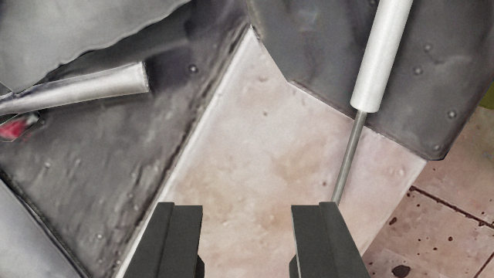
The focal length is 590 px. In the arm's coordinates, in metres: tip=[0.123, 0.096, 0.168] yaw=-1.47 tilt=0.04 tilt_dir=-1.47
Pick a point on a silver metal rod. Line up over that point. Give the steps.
Silver metal rod: pixel (24, 102)
Going straight down, the gripper lands at: (236, 113)
Offset right in the picture ≈ -0.085 m
Offset up in the picture ≈ 0.010 m
Picture right, in the arm's axes = (cos(yaw), sin(yaw)) = (cos(-1.47), sin(-1.47)) = (0.101, -0.995)
Picture up, in the arm's axes = (-sin(yaw), cos(yaw)) = (0.995, 0.101)
Move = offset right × picture right + offset up × picture up = -0.085 × (0.101, -0.995) + 0.010 × (0.995, 0.101) = (0.001, 0.086) m
Target = tip + move = (0.123, 0.096) + (0.001, 0.086) = (0.124, 0.182) m
Length of the move = √(0.001² + 0.086²) = 0.086 m
Already lined up (within 0.02 m)? 0.086 ≥ 0.02, so no
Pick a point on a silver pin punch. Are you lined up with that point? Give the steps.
Silver pin punch: pixel (387, 47)
Going straight down, the gripper lands at: (236, 113)
Offset right in the picture ≈ 0.059 m
Offset up in the picture ≈ 0.032 m
Picture right, in the arm's axes = (cos(yaw), sin(yaw)) = (cos(-1.47), sin(-1.47)) = (0.101, -0.995)
Picture up, in the arm's axes = (-sin(yaw), cos(yaw)) = (0.995, 0.101)
Move = offset right × picture right + offset up × picture up = 0.059 × (0.101, -0.995) + 0.032 × (0.995, 0.101) = (0.038, -0.055) m
Target = tip + move = (0.123, 0.096) + (0.038, -0.055) = (0.161, 0.041) m
Length of the move = √(0.038² + (-0.055)²) = 0.067 m
Lined up (within 0.02 m)? 0.067 ≥ 0.02, so no
